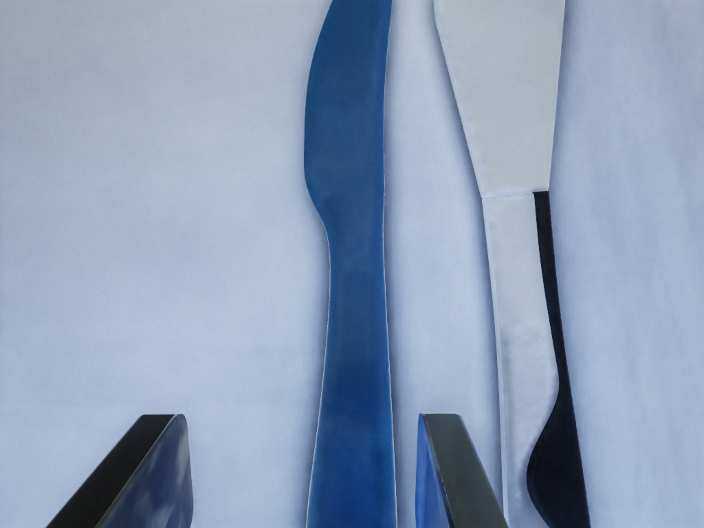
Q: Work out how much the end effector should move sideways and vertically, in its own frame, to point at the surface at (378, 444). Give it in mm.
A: Move 14mm to the right and 17mm down.
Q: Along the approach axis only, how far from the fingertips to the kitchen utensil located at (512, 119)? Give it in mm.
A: Still 49mm.
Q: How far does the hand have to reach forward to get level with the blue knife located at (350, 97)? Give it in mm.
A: Looks like 57mm.
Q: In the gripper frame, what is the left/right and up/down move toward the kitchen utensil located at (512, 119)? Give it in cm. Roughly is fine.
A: It's 5cm to the right and 6cm up.
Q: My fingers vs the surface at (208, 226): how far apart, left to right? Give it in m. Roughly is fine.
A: About 0.03m to the left, I think.
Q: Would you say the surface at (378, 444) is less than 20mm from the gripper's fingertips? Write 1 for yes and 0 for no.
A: 0
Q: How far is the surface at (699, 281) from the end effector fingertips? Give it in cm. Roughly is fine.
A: That's about 10cm.
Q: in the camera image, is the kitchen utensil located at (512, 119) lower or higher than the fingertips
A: In the camera image, the kitchen utensil located at (512, 119) appears higher than the fingertips.
